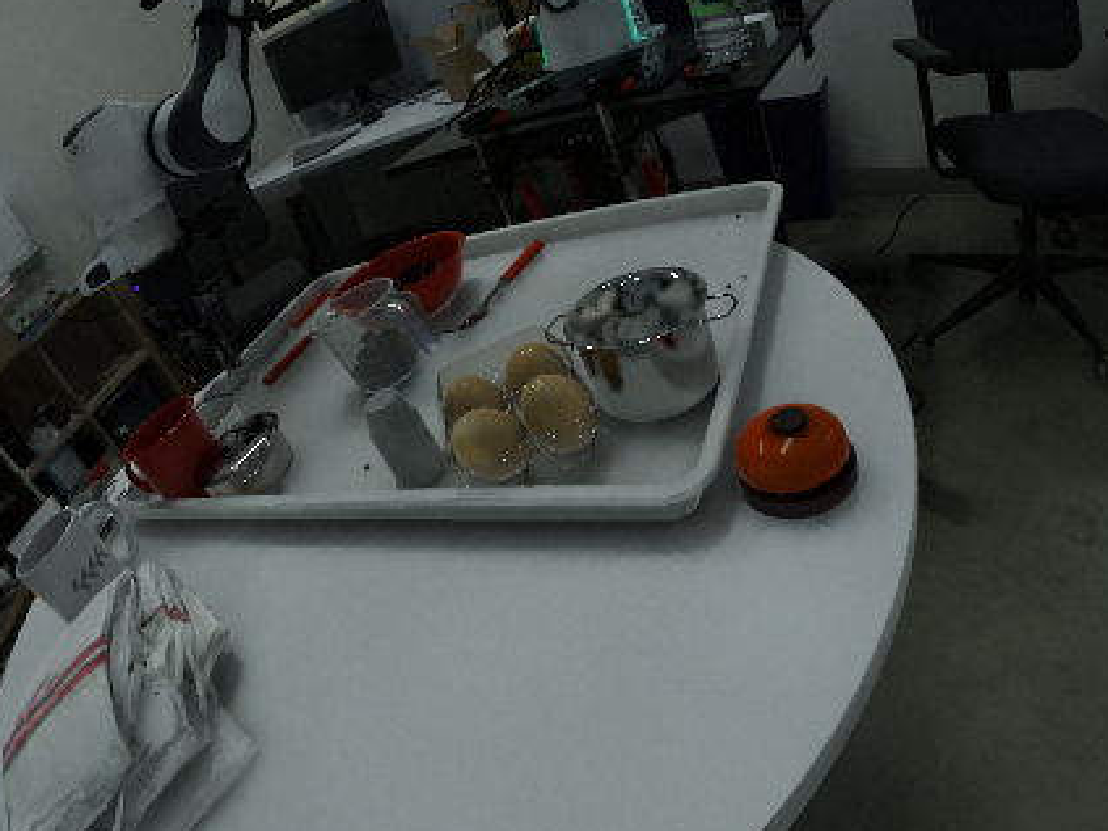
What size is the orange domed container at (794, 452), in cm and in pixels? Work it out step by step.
Real size ≈ 7.0 cm
Edges: (736, 461), (859, 461)
Size in pixels = 859 − 736 = 123 px
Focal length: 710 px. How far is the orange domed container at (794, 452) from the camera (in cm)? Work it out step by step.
Distance = focal length × real size ÷ size in pixels = 710 × 7.0 ÷ 123 = 40.4 cm
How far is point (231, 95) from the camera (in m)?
0.547
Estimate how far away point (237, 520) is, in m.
0.565
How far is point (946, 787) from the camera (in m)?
0.910
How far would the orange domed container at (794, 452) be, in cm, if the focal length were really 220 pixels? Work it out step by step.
Distance = focal length × real size ÷ size in pixels = 220 × 7.0 ÷ 123 = 12.5 cm
